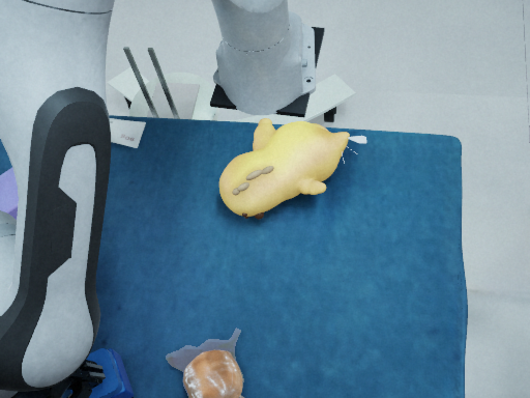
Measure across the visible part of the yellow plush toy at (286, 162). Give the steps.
Real size: about 18.1 cm
Endpoints: (242, 215), (319, 124)
Apparent size = sqrt((319 - 242)^2 + (215 - 124)^2) = 119 px
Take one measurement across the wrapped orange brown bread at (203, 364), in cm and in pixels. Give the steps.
Real size: about 9.0 cm
Endpoints: (174, 366), (237, 362)
Apparent size = sqrt((237 - 174)^2 + (366 - 362)^2) = 63 px
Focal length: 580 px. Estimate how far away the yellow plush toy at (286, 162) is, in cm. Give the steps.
Depth = focal length * real size / apparent size = 580 * 18.1 / 119 = 88.2 cm
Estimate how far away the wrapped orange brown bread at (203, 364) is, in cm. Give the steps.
Depth = focal length * real size / apparent size = 580 * 9.0 / 63 = 82.9 cm
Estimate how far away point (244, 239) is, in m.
0.893
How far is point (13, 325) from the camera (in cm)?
43.0
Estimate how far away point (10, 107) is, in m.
0.388
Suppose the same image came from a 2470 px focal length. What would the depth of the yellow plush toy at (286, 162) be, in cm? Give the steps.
Depth = focal length * real size / apparent size = 2470 * 18.1 / 119 = 375.7 cm
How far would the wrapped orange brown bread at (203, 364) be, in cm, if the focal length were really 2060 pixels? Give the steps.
Depth = focal length * real size / apparent size = 2060 * 9.0 / 63 = 294.3 cm
